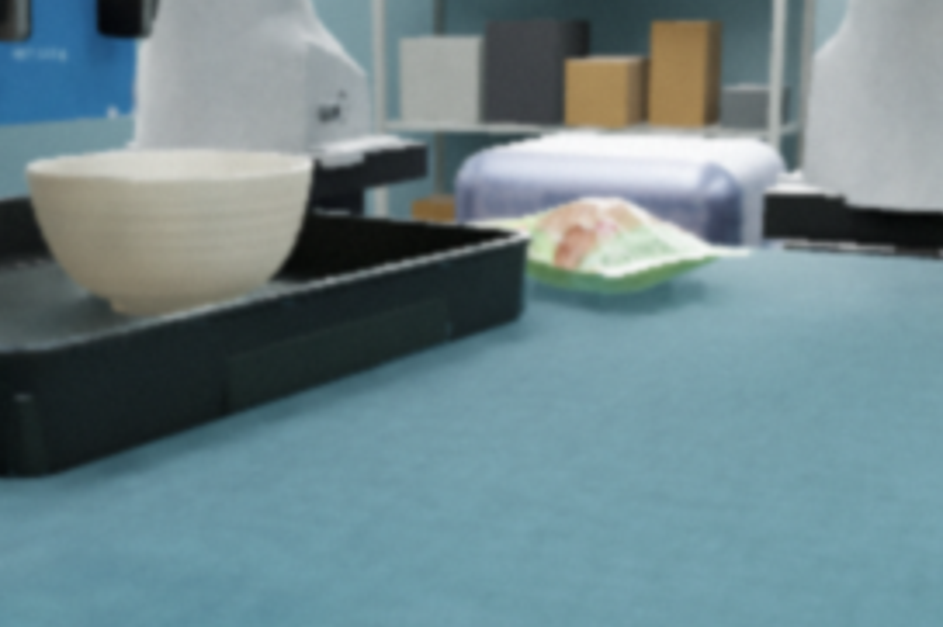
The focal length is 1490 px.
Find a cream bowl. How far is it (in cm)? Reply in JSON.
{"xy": [105, 237], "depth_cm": 57.5}
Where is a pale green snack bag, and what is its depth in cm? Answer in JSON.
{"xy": [591, 251], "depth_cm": 65.1}
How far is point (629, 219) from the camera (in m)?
0.671
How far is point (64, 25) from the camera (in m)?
0.539
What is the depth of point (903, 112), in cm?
80.5
